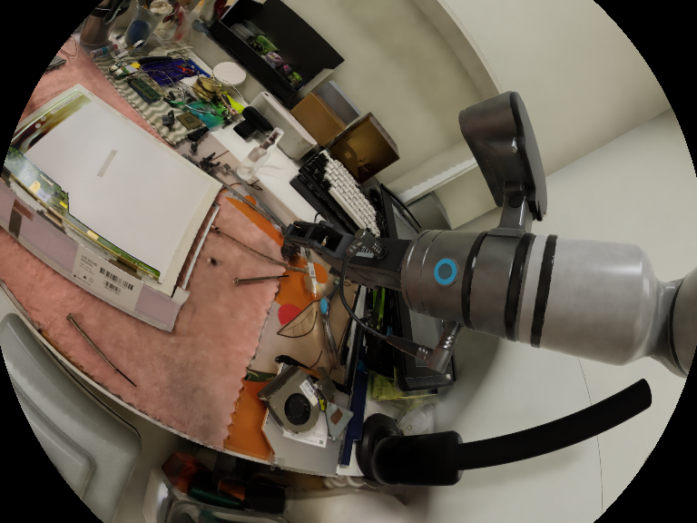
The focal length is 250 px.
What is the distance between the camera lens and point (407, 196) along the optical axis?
66.1cm

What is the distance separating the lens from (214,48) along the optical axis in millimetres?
377

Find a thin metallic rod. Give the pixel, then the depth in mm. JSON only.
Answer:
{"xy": [113, 365], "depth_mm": 135}

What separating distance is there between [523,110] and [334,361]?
0.381m

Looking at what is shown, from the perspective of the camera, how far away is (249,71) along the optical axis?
43.3 centimetres

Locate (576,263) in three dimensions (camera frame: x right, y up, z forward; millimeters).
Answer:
(92, -1, 70)

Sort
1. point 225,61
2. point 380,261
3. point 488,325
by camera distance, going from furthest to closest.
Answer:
point 225,61 > point 380,261 > point 488,325

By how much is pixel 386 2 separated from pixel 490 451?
0.984 meters

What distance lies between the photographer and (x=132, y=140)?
0.696 ft

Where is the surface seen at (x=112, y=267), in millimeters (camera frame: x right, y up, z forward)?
(-208, -5, 147)

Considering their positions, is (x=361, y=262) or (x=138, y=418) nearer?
(x=361, y=262)

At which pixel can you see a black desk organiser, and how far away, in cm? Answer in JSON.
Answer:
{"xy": [307, 51], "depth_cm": 49.4}

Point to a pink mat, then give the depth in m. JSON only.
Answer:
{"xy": [203, 334], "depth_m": 0.231}

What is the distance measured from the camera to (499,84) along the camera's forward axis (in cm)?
40.0

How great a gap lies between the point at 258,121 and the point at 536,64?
2.777 ft

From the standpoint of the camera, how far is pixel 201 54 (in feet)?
1.255

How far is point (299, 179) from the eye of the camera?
491 mm

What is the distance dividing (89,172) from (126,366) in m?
0.217

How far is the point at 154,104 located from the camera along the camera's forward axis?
0.258 meters

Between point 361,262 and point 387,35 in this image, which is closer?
point 361,262
